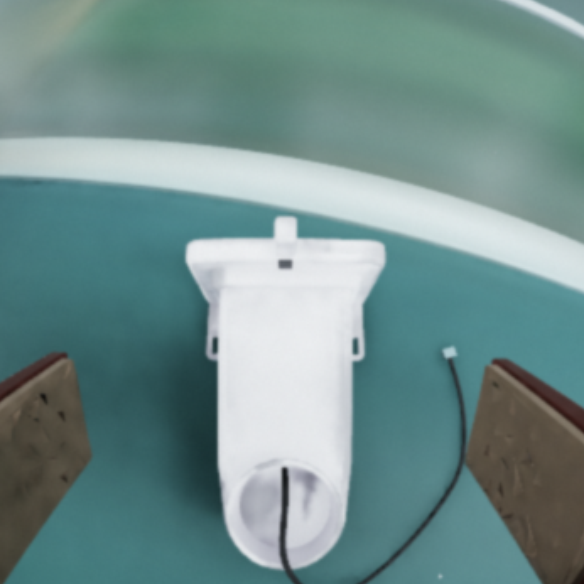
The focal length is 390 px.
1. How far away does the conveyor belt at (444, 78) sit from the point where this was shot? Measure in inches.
Roughly 12.3 in
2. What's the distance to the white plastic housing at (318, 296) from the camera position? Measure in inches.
Roughly 6.9 in
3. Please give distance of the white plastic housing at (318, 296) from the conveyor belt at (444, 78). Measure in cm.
Roughly 27.9 cm
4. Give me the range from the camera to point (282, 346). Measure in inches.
Roughly 6.6 in
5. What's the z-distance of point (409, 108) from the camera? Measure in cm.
Roughly 29.4 cm
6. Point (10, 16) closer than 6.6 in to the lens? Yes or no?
No
